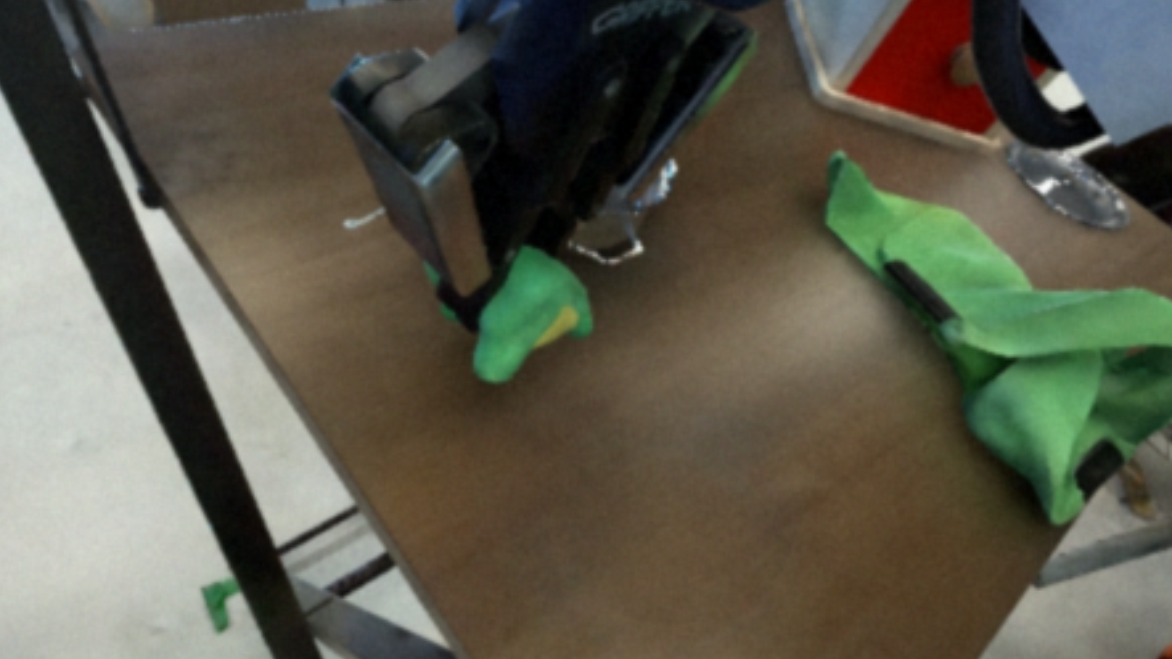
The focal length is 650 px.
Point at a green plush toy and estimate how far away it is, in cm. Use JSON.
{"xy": [556, 305], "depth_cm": 21.7}
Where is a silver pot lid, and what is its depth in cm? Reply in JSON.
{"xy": [1104, 213], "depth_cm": 47.3}
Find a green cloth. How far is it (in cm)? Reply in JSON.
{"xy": [1078, 361], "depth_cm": 29.4}
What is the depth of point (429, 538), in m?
0.22
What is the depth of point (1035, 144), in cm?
7.0
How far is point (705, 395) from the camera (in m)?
0.28
